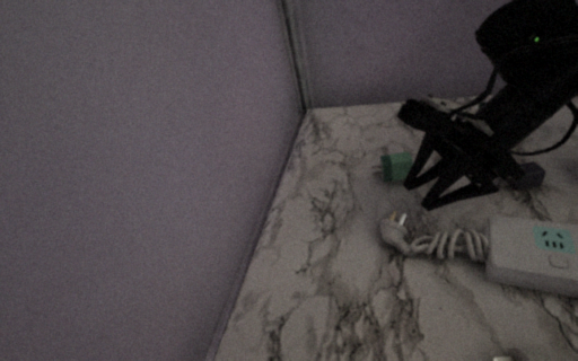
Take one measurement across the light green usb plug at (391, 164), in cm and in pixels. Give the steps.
True size ≈ 4.5 cm
Edges: (390, 154), (394, 181)
Size in the image = sqrt((394 - 390)^2 + (181 - 154)^2) = 27 px
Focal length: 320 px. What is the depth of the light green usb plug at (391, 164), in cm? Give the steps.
Depth = focal length * true size / size in the image = 320 * 4.5 / 27 = 53.3 cm
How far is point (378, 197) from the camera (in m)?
0.507
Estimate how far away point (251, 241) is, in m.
0.504
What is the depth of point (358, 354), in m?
0.337
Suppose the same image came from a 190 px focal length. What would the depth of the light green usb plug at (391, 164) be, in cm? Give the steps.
Depth = focal length * true size / size in the image = 190 * 4.5 / 27 = 31.7 cm
